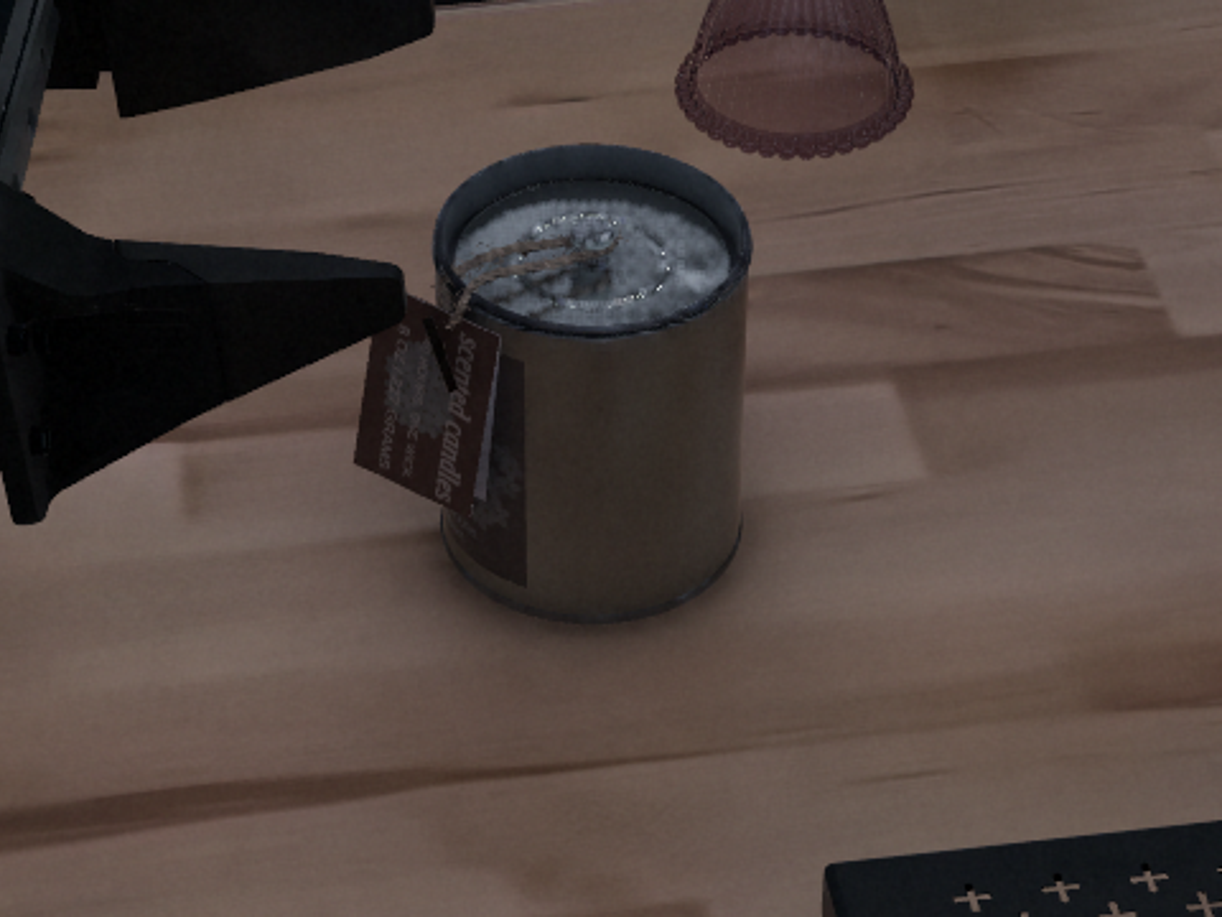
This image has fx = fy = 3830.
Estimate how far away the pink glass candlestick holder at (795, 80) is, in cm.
111.0
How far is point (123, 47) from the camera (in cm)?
76.9
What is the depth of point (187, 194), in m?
1.091
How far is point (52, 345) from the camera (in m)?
0.688
